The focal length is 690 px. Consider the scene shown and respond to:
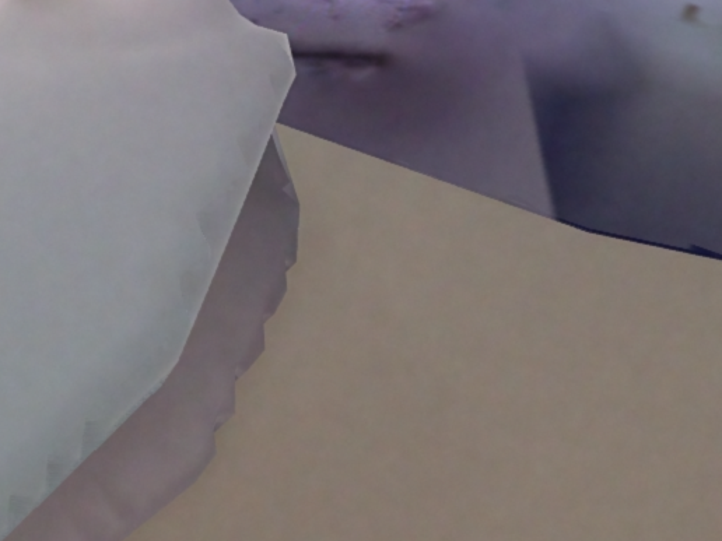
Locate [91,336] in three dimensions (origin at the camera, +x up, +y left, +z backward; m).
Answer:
(-0.006, 0.028, -0.072)

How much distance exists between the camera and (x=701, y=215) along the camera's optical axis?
0.134 meters

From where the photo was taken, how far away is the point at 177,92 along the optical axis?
8.7 cm

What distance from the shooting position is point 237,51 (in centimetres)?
9.2

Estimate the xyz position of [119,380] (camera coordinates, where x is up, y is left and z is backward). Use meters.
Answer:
(-0.011, 0.024, -0.071)

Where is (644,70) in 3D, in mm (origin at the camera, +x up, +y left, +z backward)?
(50, -70, -168)

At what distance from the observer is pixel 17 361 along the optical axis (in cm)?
7.2

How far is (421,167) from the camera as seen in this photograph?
0.140 meters

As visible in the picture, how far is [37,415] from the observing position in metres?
0.070

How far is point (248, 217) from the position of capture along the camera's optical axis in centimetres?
12.2

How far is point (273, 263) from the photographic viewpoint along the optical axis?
0.118 metres

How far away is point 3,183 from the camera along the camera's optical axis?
8.3 centimetres
